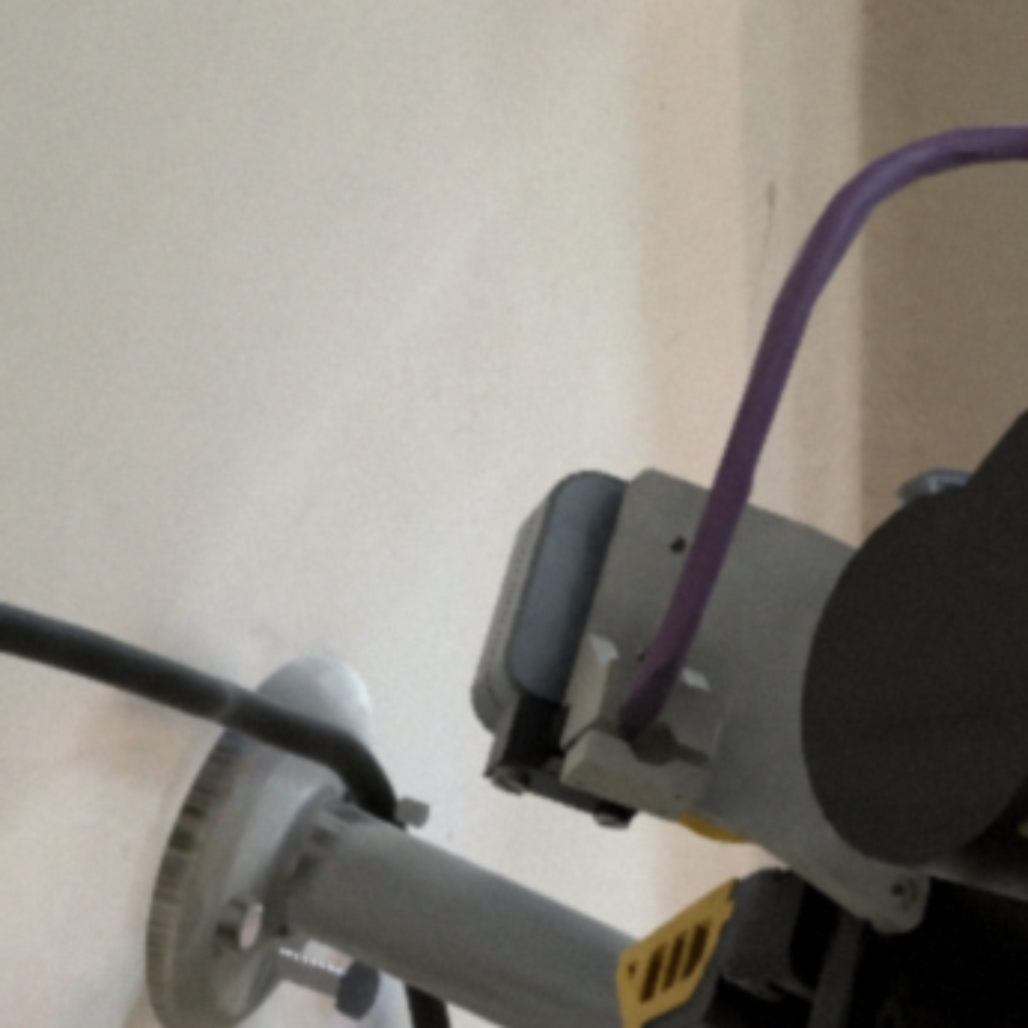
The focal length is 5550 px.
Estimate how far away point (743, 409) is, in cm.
83.9
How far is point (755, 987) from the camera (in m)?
0.919
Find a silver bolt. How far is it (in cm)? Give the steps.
Pixel: (239, 925)
Edge pixels: (229, 954), (249, 894)
Size in pixels = √((249 − 229)² + (954 − 894)²) = 63 px
True size ≈ 1.2 cm
Distance from the camera = focal length × true size ÷ size in pixels = 5550 × 1.2 ÷ 63 = 105.7 cm
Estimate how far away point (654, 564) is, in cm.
89.4
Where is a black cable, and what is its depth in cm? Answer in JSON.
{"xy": [242, 713], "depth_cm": 98.0}
